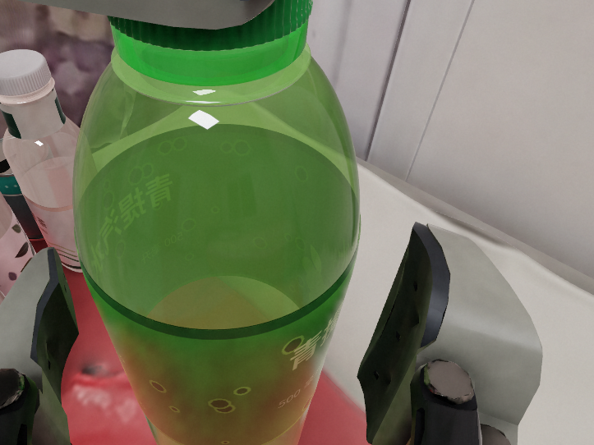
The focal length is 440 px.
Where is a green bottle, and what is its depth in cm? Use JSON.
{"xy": [258, 136], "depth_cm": 6.5}
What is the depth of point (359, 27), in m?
0.51
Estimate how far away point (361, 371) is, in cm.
12.8
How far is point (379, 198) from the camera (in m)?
0.50
